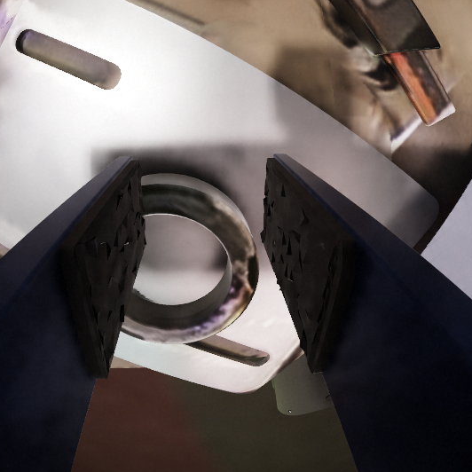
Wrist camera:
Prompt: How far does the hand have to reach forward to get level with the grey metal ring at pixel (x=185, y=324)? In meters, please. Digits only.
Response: 0.015

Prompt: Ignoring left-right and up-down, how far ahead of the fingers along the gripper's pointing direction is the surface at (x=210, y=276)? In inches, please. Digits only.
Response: 1.2

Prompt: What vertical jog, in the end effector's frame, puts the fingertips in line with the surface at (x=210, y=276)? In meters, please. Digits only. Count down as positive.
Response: 0.043

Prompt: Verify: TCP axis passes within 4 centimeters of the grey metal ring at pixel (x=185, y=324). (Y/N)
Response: N.

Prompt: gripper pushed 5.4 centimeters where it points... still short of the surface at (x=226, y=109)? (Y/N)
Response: N.

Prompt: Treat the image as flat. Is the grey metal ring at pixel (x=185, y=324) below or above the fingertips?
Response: Below.

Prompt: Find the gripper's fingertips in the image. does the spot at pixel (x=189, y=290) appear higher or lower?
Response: Lower.

